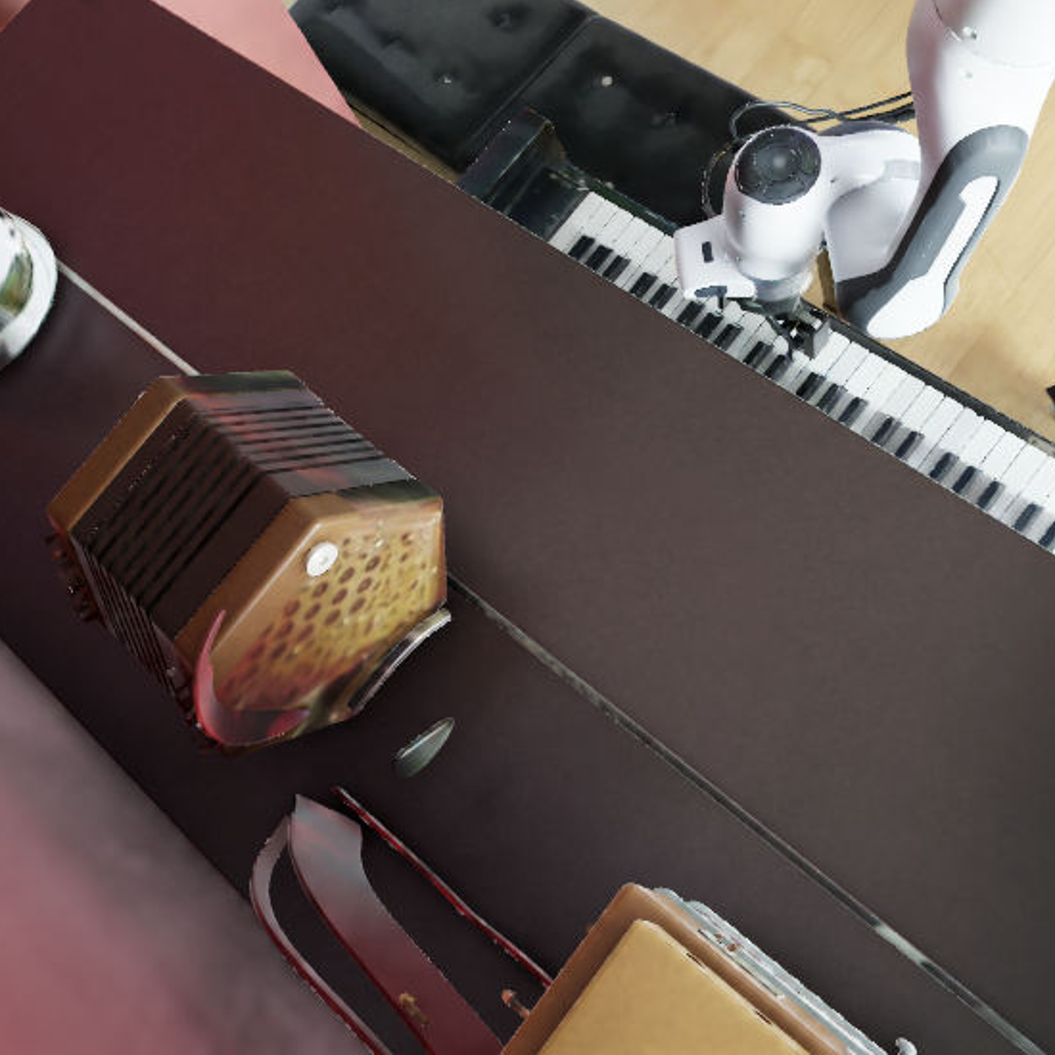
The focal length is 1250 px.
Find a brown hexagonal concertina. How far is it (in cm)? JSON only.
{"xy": [273, 538], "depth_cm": 58.7}
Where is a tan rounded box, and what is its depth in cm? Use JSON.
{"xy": [620, 1000], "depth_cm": 40.5}
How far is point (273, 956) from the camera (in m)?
0.681
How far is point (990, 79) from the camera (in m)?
0.839
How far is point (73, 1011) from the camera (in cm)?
46.7
